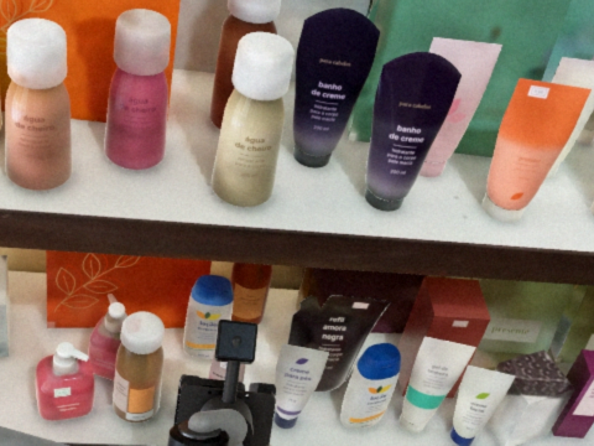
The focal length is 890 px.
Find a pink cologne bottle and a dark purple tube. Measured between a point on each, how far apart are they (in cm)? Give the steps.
Pink cologne bottle: pixel (136, 136), depth ≈ 90.9 cm
Dark purple tube: pixel (400, 104), depth ≈ 88.3 cm
Difference in the image plane ≈ 26.6 cm
Depth difference = 90.9 - 88.3 = 2.6 cm
Straight-line distance = sqrt(difference in the image plane^2 + depth difference^2) = sqrt(26.6^2 + 2.6^2) = 26.7 cm
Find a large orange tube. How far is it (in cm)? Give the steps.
Position in the image: (532, 136)
Edge pixels: (497, 134), (555, 160)
Size in the image = sqrt((555 - 497)^2 + (160 - 134)^2) = 64 px
Physical size ≈ 6.9 cm
Distance from the camera = focal length * physical size / size in the image = 890 * 6.9 / 64 = 96.0 cm
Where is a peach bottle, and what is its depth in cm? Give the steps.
Position in the image: (25, 160)
Edge pixels: (38, 18), (38, 190)
Size in the image = 190 - 18 = 172 px
Physical size ≈ 16.9 cm
Distance from the camera = focal length * physical size / size in the image = 890 * 16.9 / 172 = 87.4 cm
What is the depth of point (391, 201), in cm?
95.2
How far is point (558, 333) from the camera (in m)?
1.369
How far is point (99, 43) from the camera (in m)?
0.947
